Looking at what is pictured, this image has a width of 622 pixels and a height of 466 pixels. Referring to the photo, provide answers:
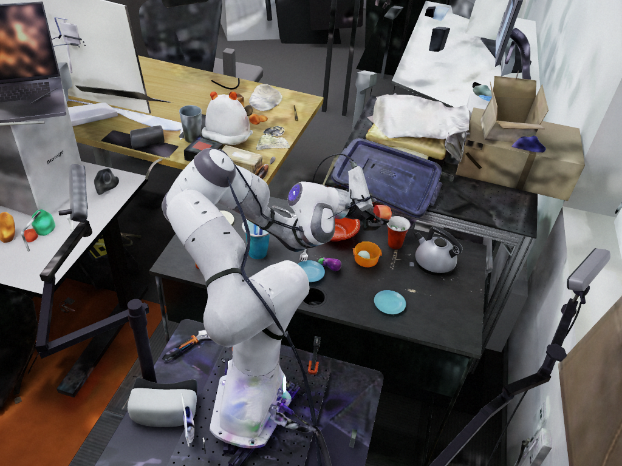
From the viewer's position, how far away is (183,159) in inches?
87.84

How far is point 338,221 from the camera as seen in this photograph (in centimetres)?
202.8

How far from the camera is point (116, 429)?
1.374m

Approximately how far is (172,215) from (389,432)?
57.45 inches

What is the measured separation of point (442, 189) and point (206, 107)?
3.709 ft

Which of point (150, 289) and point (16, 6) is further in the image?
point (150, 289)

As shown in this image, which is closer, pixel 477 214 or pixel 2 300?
pixel 477 214

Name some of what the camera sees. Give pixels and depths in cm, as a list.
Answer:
- open carton [503, 112]: 216.6 cm
- headset [157, 405]: 133.6 cm
- light blue plate [392, 301]: 176.6 cm
- white plush toy [228, 118]: 221.7 cm
- large carton [563, 147]: 208.5 cm

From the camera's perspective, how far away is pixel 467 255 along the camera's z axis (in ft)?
6.421

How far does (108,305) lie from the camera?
2.639 metres

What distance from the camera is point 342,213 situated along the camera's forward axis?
5.391ft

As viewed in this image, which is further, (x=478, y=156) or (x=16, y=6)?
(x=478, y=156)

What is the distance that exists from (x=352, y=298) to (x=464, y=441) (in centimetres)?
72.5

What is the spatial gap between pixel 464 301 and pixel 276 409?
75.9 cm

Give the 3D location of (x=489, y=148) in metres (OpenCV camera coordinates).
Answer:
(0.656, -0.309, 2.072)

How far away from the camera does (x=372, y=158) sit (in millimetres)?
2119

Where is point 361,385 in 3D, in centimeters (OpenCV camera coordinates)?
(13.7, 41.2, 152.2)

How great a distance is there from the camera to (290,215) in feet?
6.735
